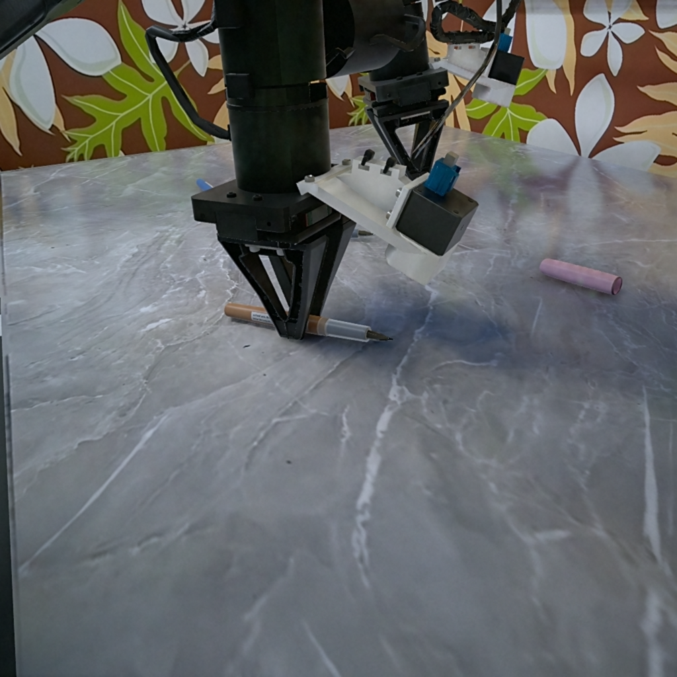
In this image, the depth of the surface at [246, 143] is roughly 36.4 cm.
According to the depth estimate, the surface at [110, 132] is 105.5 cm from the camera.
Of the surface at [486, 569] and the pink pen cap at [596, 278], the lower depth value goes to the surface at [486, 569].
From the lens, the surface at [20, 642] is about 23.2 cm away.
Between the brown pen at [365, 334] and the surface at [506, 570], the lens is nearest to the surface at [506, 570].
